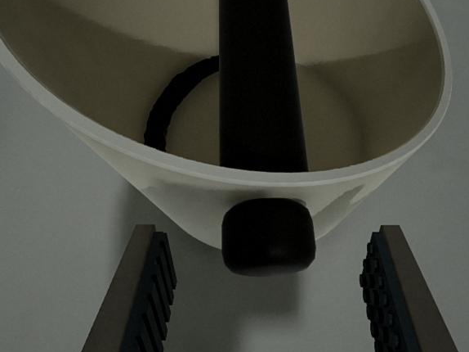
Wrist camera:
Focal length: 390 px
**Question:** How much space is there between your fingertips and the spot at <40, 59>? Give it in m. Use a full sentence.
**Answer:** The straight-line distance between the gripper tips and the spot at <40, 59> is 0.086 m.

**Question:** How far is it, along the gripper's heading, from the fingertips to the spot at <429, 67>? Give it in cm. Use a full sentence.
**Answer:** Moving straight along its axis, the tool tip reaches the level of the spot at <429, 67> after 7.9 cm.

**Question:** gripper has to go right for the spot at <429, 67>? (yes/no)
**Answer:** Yes

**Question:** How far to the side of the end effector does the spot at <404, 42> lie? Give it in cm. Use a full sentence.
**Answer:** Measured sideways from the fingers, the position of the spot at <404, 42> is 6.3 cm right.

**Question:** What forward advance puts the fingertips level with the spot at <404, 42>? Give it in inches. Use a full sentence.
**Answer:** In the pointing direction, the distance still to close between the jaws and the spot at <404, 42> is 4.2 in.

